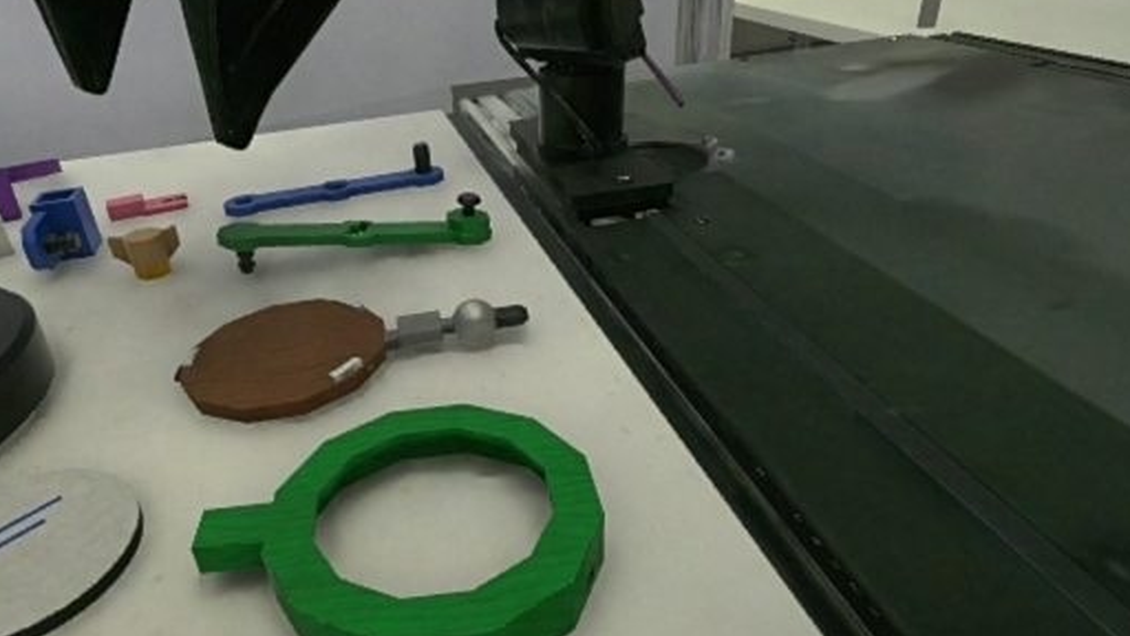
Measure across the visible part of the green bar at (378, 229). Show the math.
Physical span ≈ 15.8 cm
Edges: (225, 249), (489, 216)
Apparent span = √((489 - 225)² + (249 - 216)²) = 266 px
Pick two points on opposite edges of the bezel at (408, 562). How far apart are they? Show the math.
Physical span ≈ 10.6 cm
Edges: (293, 629), (586, 460)
Apparent span = √((586 - 293)² + (629 - 460)²) = 338 px
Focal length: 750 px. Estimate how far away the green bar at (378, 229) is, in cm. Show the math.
Distance = focal length × physical span / apparent span = 750 × 15.8 / 266 = 44.5 cm
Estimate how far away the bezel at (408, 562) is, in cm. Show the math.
Distance = focal length × physical span / apparent span = 750 × 10.6 / 338 = 23.5 cm
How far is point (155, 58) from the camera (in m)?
0.757
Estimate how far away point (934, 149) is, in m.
0.546
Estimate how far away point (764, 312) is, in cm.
37.2
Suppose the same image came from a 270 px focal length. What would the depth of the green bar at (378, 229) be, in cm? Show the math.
Distance = focal length × physical span / apparent span = 270 × 15.8 / 266 = 16.0 cm
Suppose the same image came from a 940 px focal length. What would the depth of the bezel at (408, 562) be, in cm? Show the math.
Distance = focal length × physical span / apparent span = 940 × 10.6 / 338 = 29.5 cm
